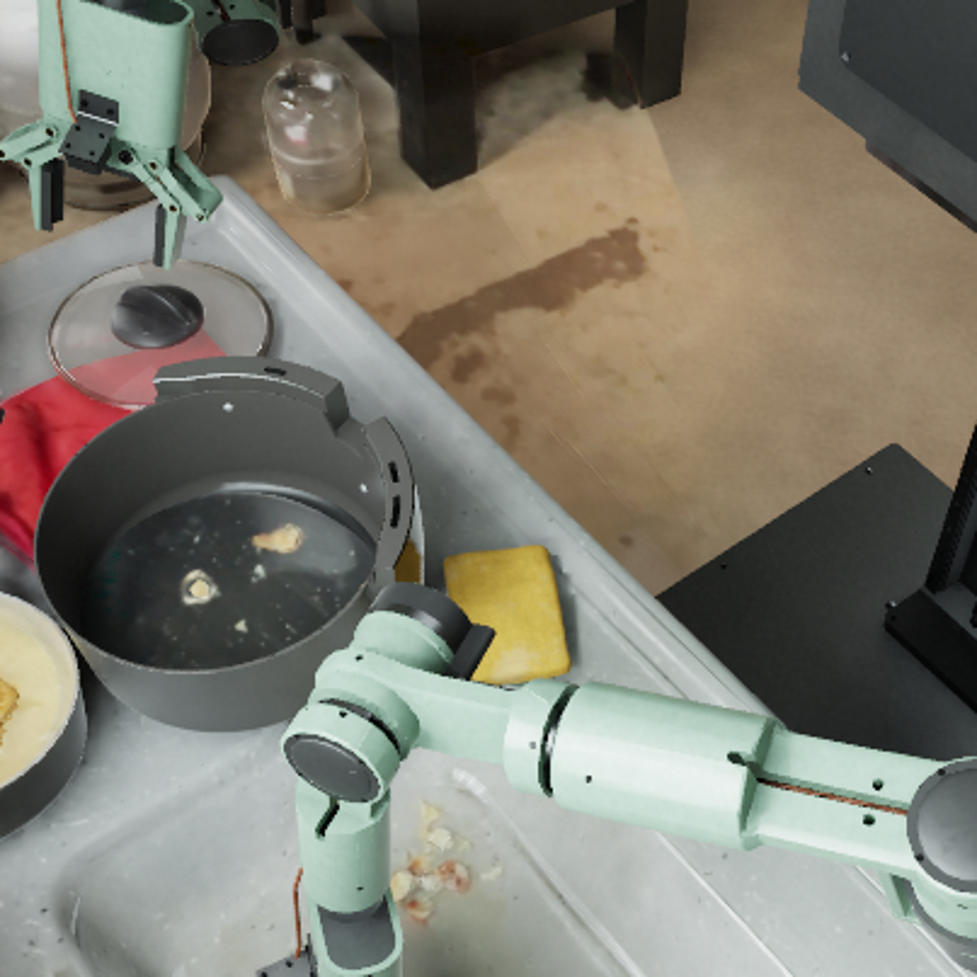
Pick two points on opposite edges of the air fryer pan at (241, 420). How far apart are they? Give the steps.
Real size ≈ 25.2 cm
Edges: (97, 676), (351, 415)
Size in pixels = √((351 - 97)² + (676 - 415)²) = 364 px
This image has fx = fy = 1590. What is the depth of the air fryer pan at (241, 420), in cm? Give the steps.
Depth = focal length · real size / size in pixels = 1590 · 25.2 / 364 = 110.1 cm
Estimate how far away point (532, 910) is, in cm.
113.5
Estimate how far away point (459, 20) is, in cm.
245.7
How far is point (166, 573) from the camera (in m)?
1.138
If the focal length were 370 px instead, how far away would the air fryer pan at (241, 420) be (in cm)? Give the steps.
Depth = focal length · real size / size in pixels = 370 · 25.2 / 364 = 25.6 cm
